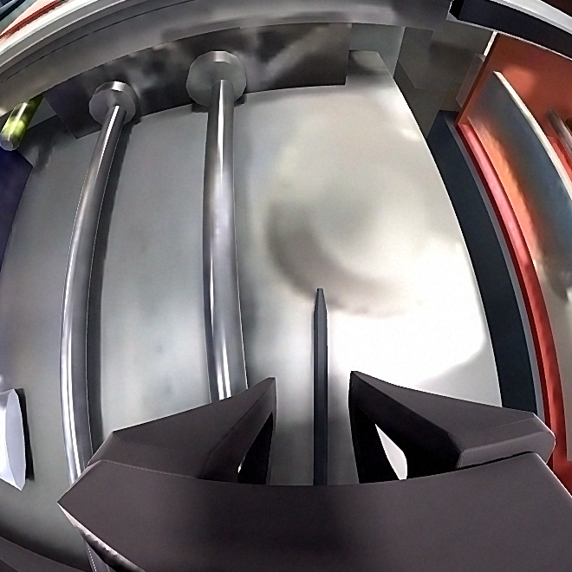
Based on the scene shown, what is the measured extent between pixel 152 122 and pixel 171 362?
18.4 centimetres

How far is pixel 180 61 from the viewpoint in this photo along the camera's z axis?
173 millimetres

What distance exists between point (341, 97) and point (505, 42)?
17.4 cm

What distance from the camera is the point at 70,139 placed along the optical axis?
21.6 centimetres

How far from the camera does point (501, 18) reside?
4.95 inches

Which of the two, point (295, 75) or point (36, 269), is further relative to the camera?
point (295, 75)

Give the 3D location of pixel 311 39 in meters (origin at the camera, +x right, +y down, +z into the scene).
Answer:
(0.015, -0.170, 0.168)

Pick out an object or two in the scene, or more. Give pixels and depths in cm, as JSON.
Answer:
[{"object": "thin dark stick", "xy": [323, 445], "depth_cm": 12.9}]

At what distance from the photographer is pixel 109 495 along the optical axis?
0.030 meters

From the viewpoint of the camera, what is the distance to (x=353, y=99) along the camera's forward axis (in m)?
0.204

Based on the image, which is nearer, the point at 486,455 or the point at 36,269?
the point at 486,455

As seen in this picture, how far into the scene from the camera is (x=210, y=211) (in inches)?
5.67

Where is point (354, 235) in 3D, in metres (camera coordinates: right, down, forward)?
(0.038, -0.028, 0.168)

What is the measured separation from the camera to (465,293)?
0.154 metres

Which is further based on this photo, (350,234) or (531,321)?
(531,321)

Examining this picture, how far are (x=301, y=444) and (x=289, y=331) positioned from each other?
0.056 m

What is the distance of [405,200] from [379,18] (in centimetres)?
13.2

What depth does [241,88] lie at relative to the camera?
0.190 metres
